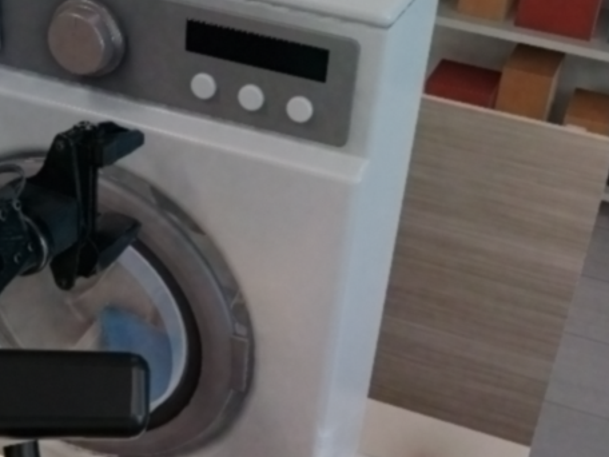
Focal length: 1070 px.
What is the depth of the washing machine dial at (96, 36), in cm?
65.6
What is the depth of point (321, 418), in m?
0.744
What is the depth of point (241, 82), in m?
0.651
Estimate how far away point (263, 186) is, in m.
0.664
